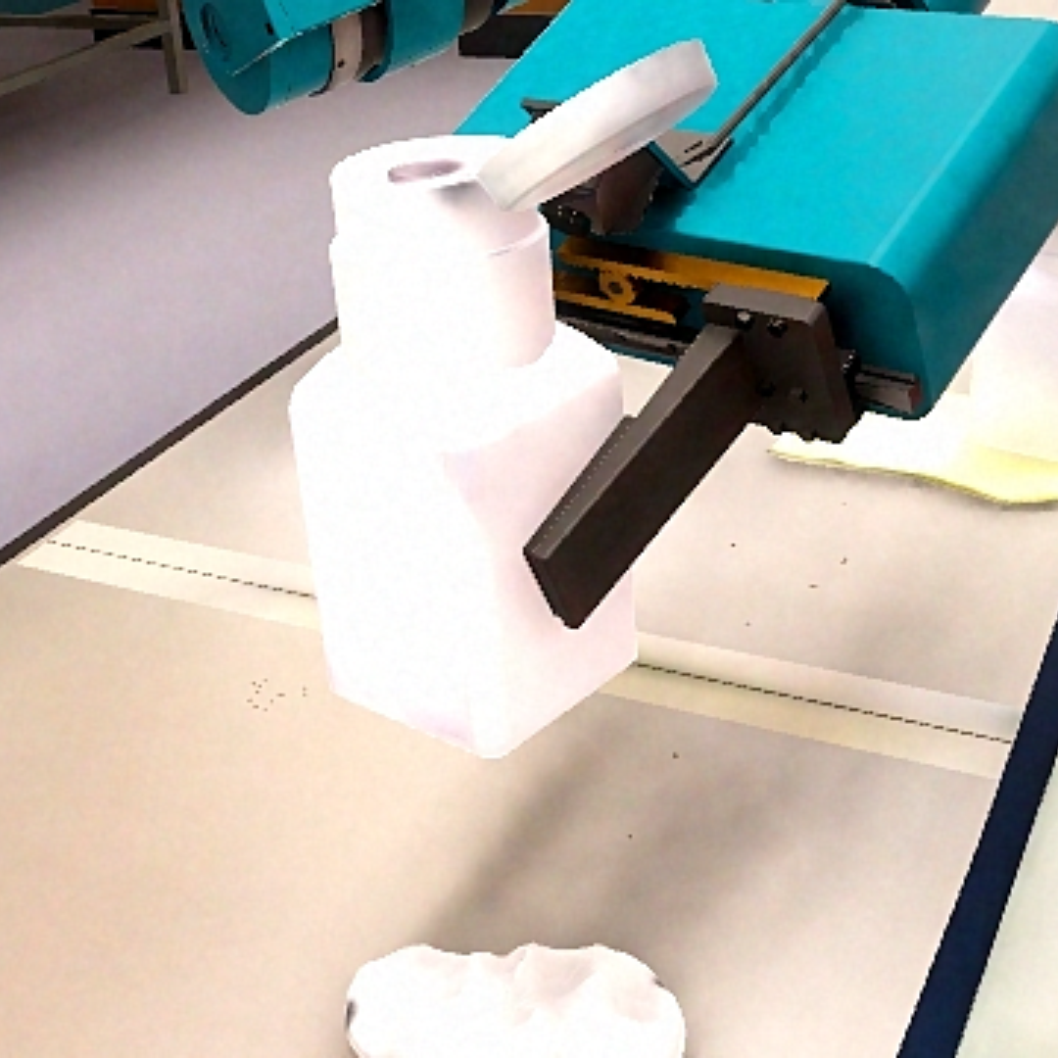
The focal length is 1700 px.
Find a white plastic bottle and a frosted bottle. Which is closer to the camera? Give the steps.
White plastic bottle: pixel (454, 615), depth ≈ 35.0 cm
Frosted bottle: pixel (1033, 357), depth ≈ 63.7 cm
Compare the depths: 35.0 < 63.7
Closer: white plastic bottle
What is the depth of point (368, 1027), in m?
0.411
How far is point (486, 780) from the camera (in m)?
0.511
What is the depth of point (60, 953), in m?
0.459
